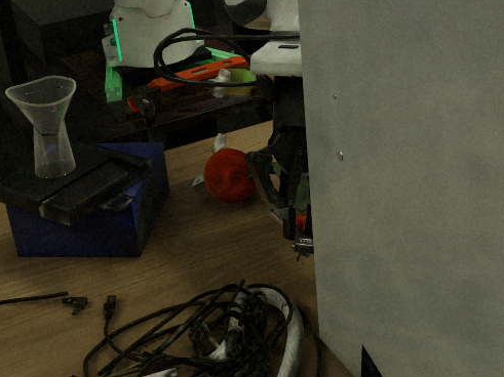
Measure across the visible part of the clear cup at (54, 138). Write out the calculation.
Real size ≈ 13.2 cm
Endpoints: (38, 79), (65, 174)
Size in the image = sqrt((65 - 38)^2 + (174 - 79)^2) = 99 px
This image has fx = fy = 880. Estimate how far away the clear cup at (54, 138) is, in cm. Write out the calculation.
Depth = focal length * real size / size in the image = 880 * 13.2 / 99 = 117.3 cm
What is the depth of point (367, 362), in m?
0.84
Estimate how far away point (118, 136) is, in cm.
142.4
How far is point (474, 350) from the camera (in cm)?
65.0
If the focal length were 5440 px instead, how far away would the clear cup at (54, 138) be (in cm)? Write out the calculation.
Depth = focal length * real size / size in the image = 5440 * 13.2 / 99 = 725.3 cm
